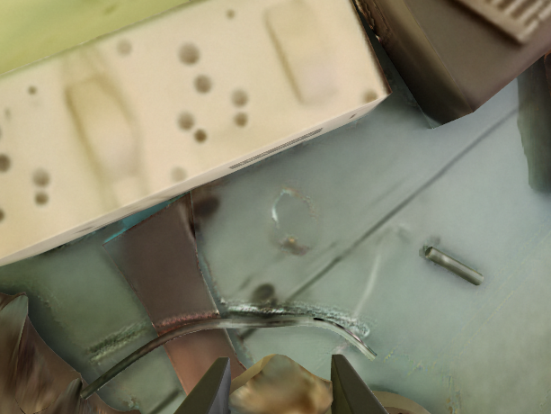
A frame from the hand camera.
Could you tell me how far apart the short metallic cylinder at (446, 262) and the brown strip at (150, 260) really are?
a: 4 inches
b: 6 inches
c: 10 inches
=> b
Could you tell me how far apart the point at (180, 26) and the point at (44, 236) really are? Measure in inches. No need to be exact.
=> 4 inches
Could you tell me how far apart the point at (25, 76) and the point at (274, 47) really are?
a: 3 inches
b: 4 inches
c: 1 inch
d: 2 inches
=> b
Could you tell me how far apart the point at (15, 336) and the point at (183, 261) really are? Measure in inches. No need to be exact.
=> 3 inches
